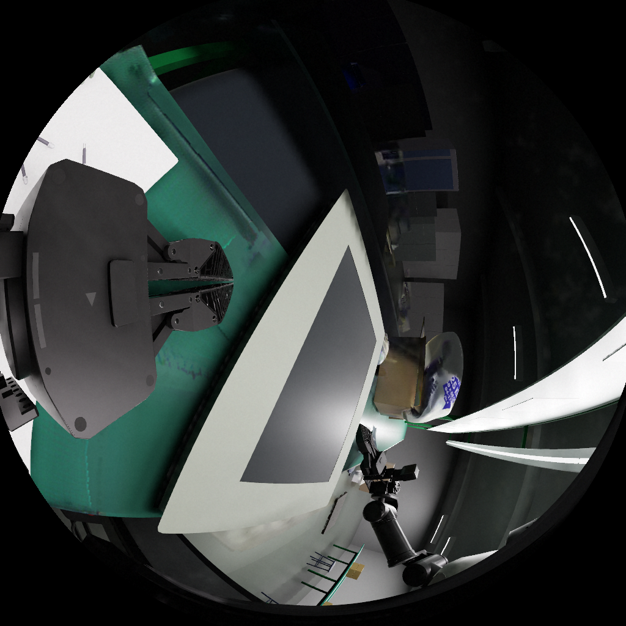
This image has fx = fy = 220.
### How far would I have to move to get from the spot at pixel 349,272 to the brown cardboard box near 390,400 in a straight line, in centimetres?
56.4 centimetres

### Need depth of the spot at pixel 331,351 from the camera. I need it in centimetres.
35.1 centimetres

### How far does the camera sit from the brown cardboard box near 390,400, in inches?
29.3 inches

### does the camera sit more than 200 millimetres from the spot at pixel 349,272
Yep

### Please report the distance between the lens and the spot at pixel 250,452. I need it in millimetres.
198 millimetres

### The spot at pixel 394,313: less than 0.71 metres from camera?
Nope

